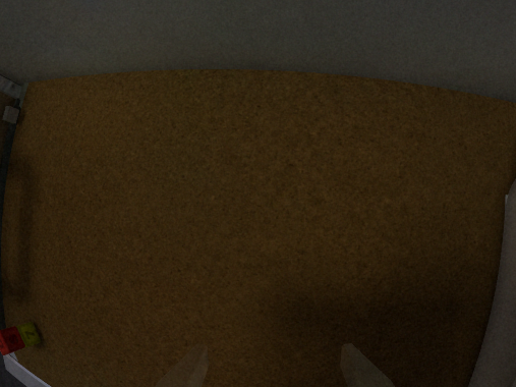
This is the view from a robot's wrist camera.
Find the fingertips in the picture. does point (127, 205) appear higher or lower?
higher
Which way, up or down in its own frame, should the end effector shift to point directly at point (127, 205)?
up
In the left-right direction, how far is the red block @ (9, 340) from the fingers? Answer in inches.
14.1 inches left
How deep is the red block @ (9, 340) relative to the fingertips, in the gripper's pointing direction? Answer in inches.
about 3.3 inches
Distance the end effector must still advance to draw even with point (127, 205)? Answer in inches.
about 5.4 inches
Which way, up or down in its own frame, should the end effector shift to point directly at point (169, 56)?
up
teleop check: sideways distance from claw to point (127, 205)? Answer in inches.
6.4 inches left
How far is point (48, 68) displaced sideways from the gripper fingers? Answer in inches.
12.6 inches left
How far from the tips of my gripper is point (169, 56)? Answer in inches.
about 11.5 inches
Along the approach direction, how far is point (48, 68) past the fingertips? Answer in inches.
about 5.2 inches
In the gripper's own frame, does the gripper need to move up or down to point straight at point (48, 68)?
up
